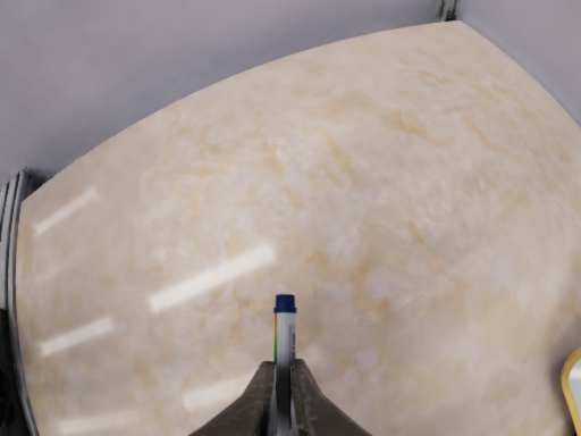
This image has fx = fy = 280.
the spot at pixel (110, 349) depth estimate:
0.175 meters
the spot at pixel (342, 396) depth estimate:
0.150 meters
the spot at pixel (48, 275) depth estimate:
0.209 meters
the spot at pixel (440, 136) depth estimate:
0.223 meters
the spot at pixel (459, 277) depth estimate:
0.172 meters
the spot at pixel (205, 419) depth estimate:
0.150 meters
